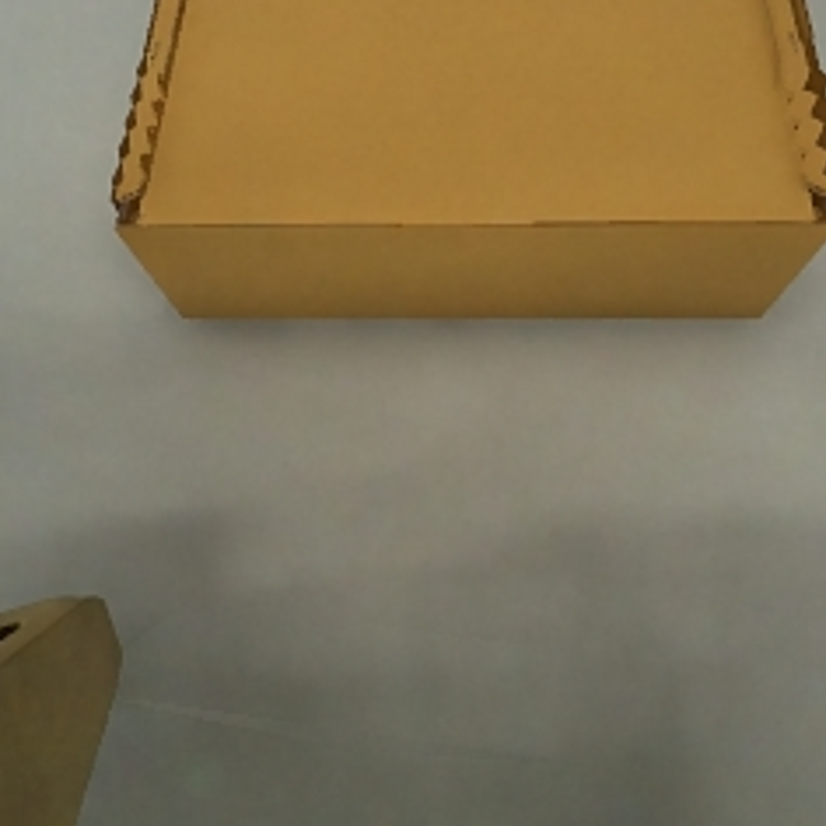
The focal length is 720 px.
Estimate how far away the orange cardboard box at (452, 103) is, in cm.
15.2
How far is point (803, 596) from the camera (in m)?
0.15
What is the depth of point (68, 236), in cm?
19.6
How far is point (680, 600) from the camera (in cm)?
15.4
